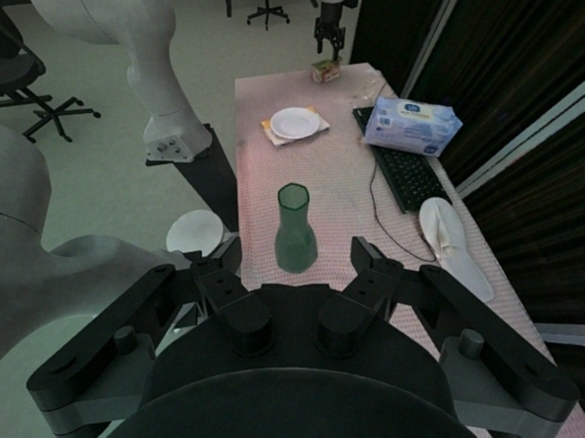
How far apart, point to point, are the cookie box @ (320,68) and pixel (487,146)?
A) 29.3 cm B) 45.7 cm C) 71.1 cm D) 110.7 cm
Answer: C
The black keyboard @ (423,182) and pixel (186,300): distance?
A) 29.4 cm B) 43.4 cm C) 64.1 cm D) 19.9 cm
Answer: C
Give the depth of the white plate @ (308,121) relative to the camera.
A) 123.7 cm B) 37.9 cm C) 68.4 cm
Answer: C
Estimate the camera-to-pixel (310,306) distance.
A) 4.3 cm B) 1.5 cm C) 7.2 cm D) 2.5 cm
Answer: C
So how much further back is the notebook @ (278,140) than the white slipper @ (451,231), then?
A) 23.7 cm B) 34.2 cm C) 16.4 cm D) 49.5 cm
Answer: C
